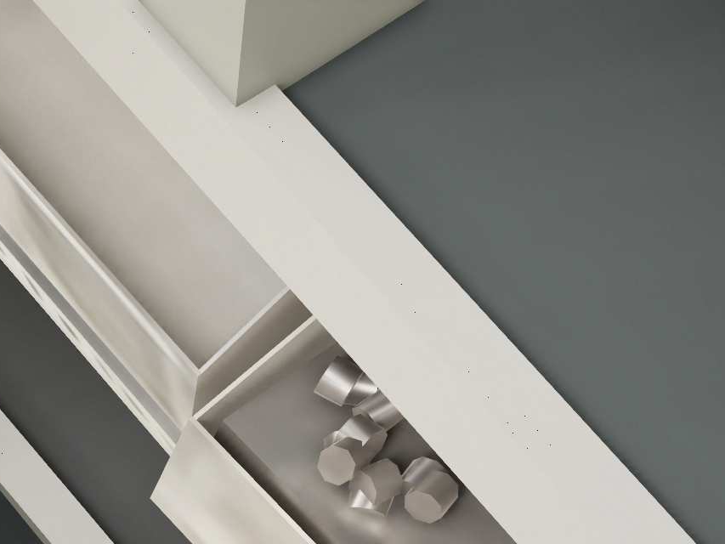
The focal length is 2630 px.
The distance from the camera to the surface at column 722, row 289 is 879 mm.
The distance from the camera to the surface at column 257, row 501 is 1030 mm.
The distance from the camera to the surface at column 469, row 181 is 891 mm.
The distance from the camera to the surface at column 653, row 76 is 919 mm.
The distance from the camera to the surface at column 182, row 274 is 1148 mm.
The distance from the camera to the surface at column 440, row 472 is 1019 mm.
